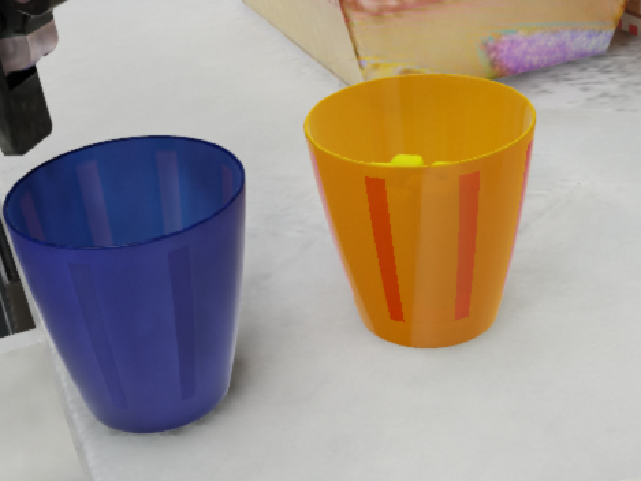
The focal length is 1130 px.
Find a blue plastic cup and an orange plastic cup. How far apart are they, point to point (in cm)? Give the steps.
Blue plastic cup: at (130, 320), depth ≈ 34.1 cm
Orange plastic cup: at (424, 290), depth ≈ 38.1 cm
Difference in the image plane ≈ 9.5 cm
Depth difference = 38.1 − 34.1 = 4.0 cm
Distance = √(difference in the image plane² + depth difference²) = √(9.5² + 4.0²) = 10.3 cm
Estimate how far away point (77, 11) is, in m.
0.817
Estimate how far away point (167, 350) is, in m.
0.350
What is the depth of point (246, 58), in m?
0.691
